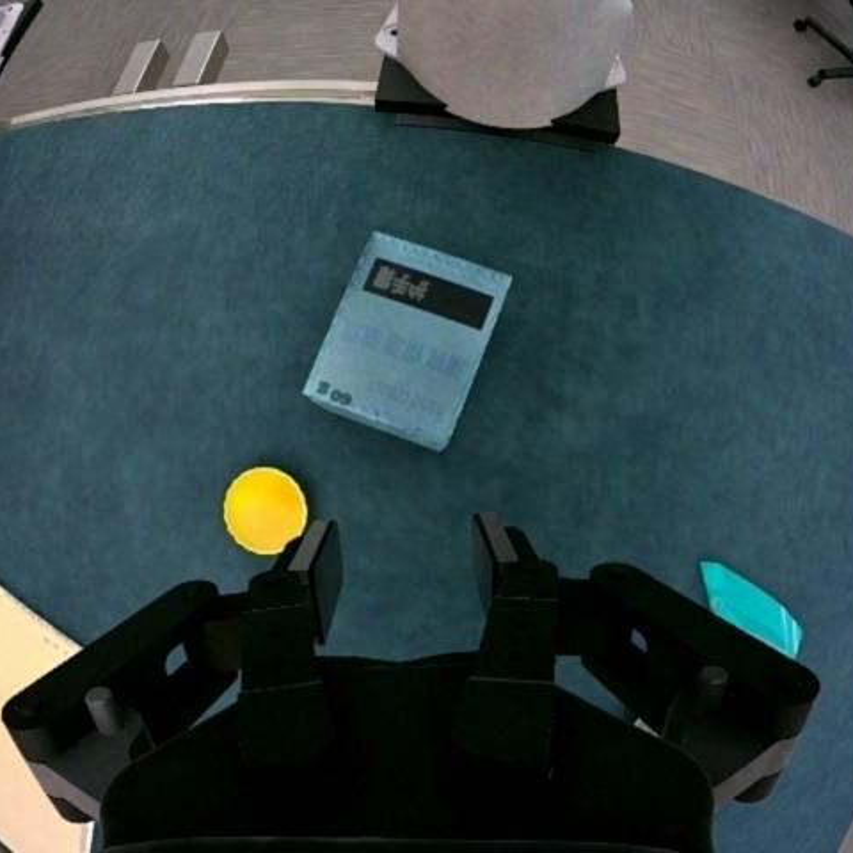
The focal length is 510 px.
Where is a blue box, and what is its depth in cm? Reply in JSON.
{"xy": [395, 359], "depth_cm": 22.4}
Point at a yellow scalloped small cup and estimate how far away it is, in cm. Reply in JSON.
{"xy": [269, 521], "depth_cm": 28.3}
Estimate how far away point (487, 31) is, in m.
0.225
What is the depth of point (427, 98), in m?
0.293
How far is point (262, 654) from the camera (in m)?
0.072
